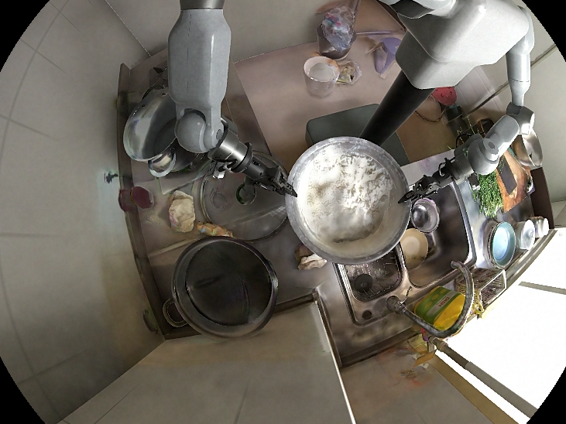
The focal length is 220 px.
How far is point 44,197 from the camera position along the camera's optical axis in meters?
0.33

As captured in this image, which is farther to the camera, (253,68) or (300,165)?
(253,68)

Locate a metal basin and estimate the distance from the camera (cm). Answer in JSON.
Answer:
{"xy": [376, 251], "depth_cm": 56.2}

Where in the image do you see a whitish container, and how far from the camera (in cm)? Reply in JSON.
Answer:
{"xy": [321, 80], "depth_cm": 133.6}

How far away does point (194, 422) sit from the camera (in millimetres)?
202

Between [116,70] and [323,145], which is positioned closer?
[323,145]

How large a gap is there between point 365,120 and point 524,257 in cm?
121.3

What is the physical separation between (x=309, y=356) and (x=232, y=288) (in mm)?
336

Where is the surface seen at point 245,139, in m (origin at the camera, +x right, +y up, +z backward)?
(-0.133, 0.259, -0.752)

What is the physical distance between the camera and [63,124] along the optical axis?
1.349ft

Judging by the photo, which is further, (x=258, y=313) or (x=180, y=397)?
(x=258, y=313)

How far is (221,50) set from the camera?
282mm

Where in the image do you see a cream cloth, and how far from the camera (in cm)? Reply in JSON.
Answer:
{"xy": [183, 207], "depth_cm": 68.6}

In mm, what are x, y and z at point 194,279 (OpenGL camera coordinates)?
(-273, -208, -619)

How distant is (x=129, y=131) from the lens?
21.23 inches

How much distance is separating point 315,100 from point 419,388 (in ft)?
5.88

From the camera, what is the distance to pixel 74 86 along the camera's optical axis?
45.2 cm

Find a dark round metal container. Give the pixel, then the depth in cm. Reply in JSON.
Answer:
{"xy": [225, 273], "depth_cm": 61.8}

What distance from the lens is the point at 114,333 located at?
432 mm

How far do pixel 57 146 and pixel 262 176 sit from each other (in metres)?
0.65

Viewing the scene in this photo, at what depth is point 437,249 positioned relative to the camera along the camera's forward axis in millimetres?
877

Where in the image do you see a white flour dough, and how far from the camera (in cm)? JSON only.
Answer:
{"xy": [355, 181], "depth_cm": 66.3}
